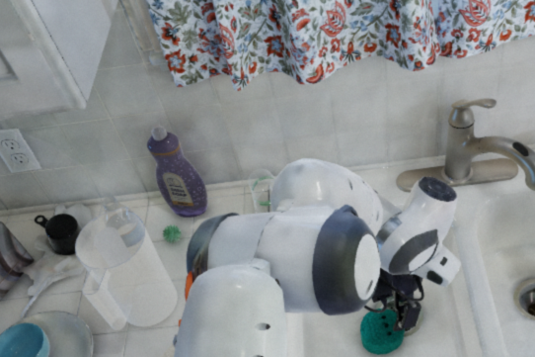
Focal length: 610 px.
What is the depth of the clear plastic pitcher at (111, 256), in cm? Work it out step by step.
Actual size ≈ 22.8 cm
Edges: (93, 218), (146, 326)
Size in the image = √((146 − 93)² + (326 − 218)²) = 120 px
Depth = focal length × actual size / size in the image = 610 × 22.8 / 120 = 115.9 cm
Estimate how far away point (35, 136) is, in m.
1.27
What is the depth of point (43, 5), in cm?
76.4
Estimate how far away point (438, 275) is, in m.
1.10
